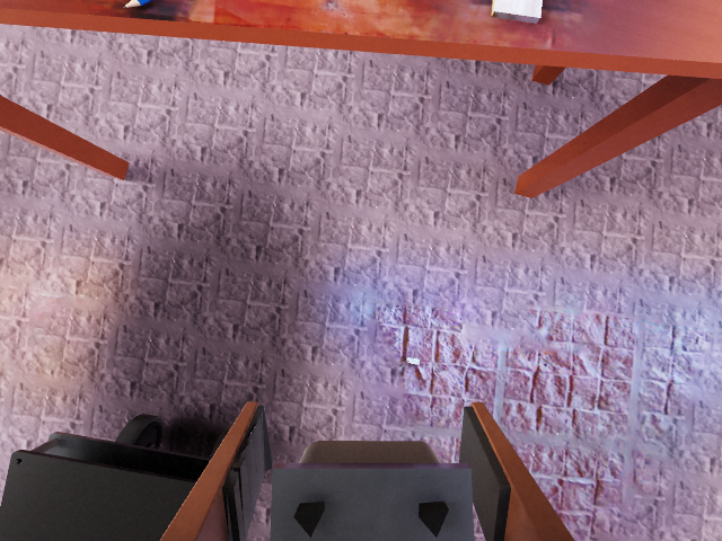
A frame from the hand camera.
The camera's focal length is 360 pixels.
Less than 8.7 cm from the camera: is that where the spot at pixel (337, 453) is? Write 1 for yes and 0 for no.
1

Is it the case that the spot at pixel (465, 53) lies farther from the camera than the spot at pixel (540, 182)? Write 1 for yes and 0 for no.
0

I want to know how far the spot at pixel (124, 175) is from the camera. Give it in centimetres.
114.9 cm

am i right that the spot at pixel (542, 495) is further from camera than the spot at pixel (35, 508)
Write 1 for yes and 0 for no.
0

